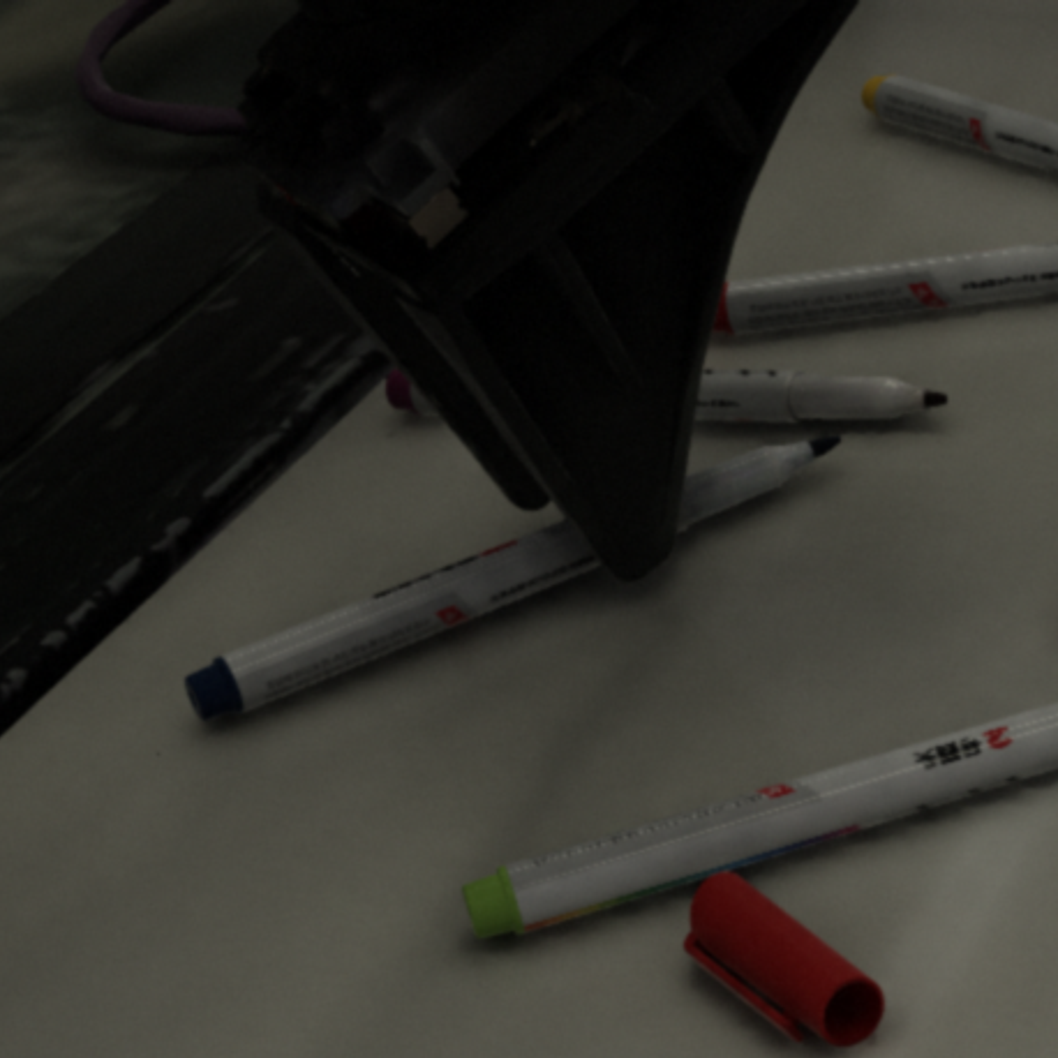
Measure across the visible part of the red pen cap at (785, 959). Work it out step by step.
Physical size ≈ 1.4 cm
Endpoints: (750, 1004), (808, 931)
Apparent size = √((808 - 750)² + (1004 - 931)²) = 93 px
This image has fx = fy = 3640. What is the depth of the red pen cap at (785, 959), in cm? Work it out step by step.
Distance = focal length × physical size / apparent size = 3640 × 1.4 / 93 = 54.8 cm
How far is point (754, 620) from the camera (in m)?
0.654
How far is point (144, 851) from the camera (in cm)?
63.1
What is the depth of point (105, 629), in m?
0.713
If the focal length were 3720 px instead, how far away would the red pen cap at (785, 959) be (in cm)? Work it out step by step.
Distance = focal length × physical size / apparent size = 3720 × 1.4 / 93 = 56.0 cm
